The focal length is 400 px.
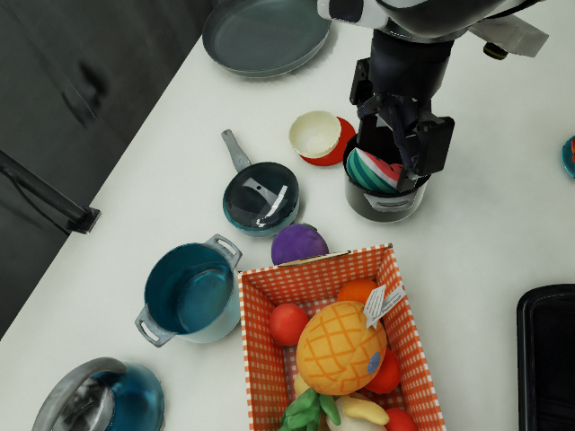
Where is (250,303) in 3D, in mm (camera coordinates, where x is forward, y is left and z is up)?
(454, 42, -100)

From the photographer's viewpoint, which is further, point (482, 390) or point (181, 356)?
point (181, 356)

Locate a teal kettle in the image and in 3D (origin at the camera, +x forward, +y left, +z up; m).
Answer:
(136, 385), at (0.471, 0.179, -0.201)

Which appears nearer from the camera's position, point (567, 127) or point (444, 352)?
point (444, 352)

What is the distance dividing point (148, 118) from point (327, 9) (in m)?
0.486

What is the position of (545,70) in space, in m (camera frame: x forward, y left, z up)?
(0.640, -0.415, 0.233)

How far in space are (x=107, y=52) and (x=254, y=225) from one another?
1.051 metres

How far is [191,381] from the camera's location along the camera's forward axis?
0.509 meters

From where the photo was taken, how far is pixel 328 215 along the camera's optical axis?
585mm

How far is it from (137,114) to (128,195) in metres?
0.922

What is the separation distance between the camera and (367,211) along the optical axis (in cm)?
53.0

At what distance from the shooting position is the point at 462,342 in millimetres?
478

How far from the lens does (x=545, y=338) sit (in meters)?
0.463

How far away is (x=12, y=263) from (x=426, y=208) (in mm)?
1083

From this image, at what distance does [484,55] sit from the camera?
67.5 centimetres

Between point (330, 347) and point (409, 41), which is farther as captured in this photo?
point (330, 347)

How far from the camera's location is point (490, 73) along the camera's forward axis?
25.81 inches

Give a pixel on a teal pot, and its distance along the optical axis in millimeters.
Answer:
(199,285), 567 millimeters

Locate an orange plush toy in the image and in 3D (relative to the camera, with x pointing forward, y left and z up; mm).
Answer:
(358,353), at (379, -67, -131)

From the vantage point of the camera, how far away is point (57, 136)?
114.3 centimetres
